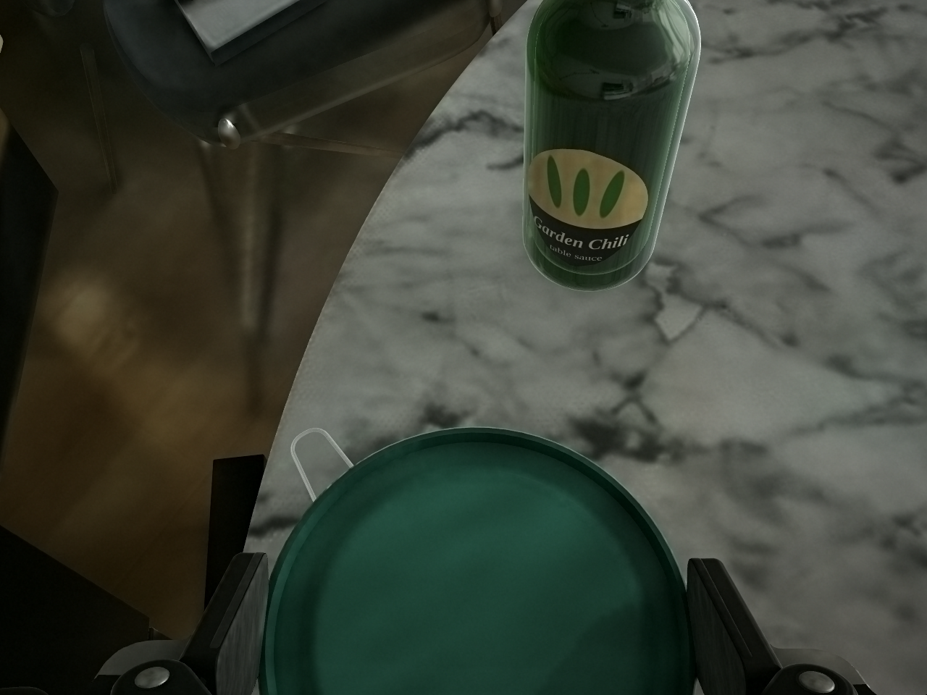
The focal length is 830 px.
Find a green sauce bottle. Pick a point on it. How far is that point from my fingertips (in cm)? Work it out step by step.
Where the fingertips would meet: pixel (474, 568), depth ≈ 18.1 cm
Green sauce bottle: pixel (582, 199), depth ≈ 24.8 cm
Forward = object depth - fingertip depth = 24.8 - 18.1 = 6.7 cm
Right of the fingertips ≈ 3.3 cm
Down from the fingertips ≈ -9.2 cm
Straight-line distance = √(forward² + right² + down²) = √(6.7² + 3.3² + (-9.2)²) = 11.8 cm
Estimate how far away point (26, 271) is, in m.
0.469
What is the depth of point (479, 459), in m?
0.186
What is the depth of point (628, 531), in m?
0.178
